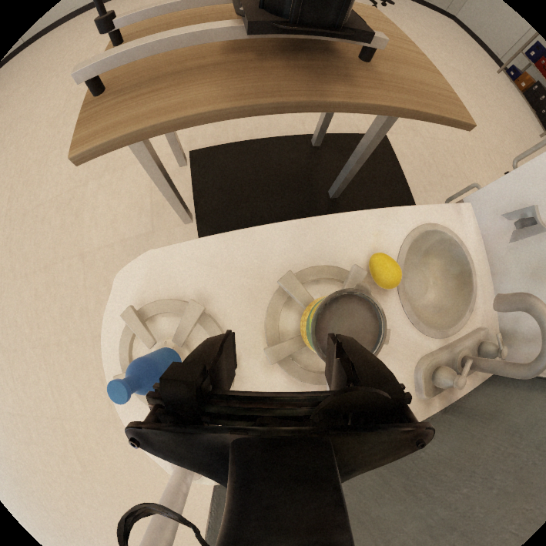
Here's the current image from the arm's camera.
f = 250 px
the tap handle at (447, 375) → the yellow lemon at (388, 267) length (inches):
6.0
the sink bowl at (451, 301) → pixel (505, 273) length (inches):
4.2
the spout at (510, 305) → pixel (345, 74) length (inches):
12.2
pixel (487, 202) → pixel (405, 58) length (inches):
10.4
pixel (155, 256) → pixel (127, 138) length (inches):
5.2
estimated depth of the sink bowl at (451, 301) (inches):
12.2
